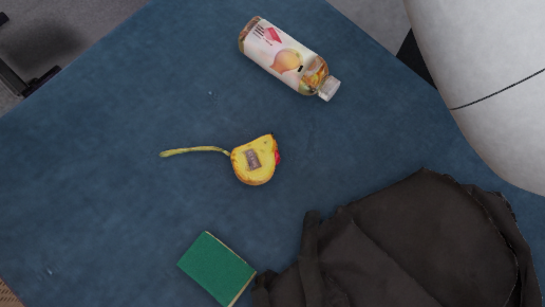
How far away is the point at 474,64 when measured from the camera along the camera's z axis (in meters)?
0.273

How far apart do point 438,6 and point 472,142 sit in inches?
3.85

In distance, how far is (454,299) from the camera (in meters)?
0.633

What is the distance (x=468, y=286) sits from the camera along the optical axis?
61.8 cm

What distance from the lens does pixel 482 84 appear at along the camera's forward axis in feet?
0.900

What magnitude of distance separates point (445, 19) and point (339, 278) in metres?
0.442

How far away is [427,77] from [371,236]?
1.573 feet

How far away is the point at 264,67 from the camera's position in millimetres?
741

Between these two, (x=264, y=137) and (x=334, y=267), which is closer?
(x=334, y=267)

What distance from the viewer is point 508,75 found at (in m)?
0.263

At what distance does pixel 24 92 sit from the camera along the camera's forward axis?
1.545m

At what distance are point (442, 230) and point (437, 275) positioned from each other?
70 mm

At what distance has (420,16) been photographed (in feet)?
0.968

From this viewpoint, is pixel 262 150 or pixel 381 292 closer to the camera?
pixel 381 292

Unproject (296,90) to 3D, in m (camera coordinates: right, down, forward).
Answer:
(0.040, -0.104, 0.737)

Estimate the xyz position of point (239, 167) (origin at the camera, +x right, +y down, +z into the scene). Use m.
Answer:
(-0.051, 0.023, 0.675)

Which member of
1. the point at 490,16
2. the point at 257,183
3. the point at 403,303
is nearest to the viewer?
the point at 490,16
